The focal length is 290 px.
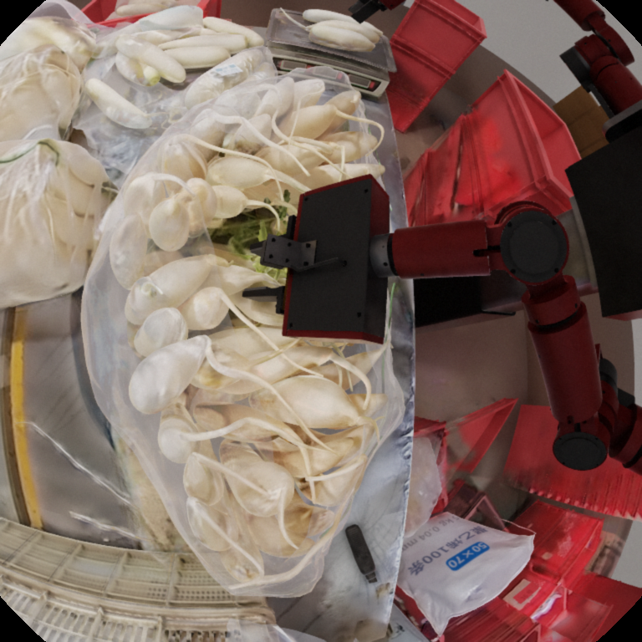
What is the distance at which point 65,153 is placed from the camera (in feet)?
0.746

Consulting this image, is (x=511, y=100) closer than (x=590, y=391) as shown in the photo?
No

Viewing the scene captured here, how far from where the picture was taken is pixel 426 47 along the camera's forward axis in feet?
3.356

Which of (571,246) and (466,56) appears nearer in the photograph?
(571,246)

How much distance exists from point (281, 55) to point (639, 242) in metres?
0.809

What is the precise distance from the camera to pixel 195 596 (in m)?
0.253

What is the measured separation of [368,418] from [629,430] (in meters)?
0.346

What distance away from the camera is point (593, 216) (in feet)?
1.046

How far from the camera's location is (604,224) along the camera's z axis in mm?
298

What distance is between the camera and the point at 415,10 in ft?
2.698

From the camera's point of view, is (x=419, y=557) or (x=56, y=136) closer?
(x=56, y=136)

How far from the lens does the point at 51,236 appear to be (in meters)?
0.218

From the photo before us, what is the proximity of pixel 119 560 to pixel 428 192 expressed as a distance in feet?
5.217

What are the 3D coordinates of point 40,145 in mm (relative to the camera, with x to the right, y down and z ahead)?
(-333, -208, 183)

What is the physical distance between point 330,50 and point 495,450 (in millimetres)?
2143

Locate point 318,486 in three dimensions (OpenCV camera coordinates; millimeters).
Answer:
(-4, 206, 324)

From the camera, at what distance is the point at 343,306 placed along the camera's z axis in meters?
0.233
